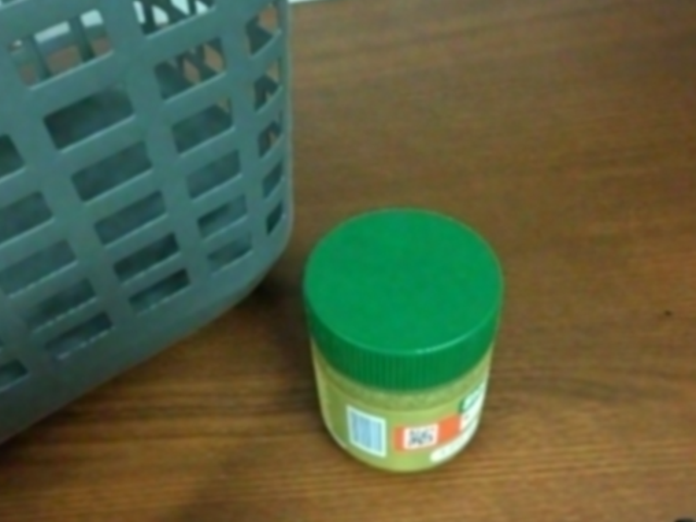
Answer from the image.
depth difference (the surface at (456, 452) farther than the grey plastic basket at pixel (84, 265)) (centimeters) = 3.8
distance camera to the surface at (10, 243) (centimeters) = 18.5
camera range to the jar at pixel (422, 441) (centimeters) = 22.7
point-to-point distance the grey plastic basket at pixel (84, 265)–the surface at (456, 452) (centimeters) = 15.9
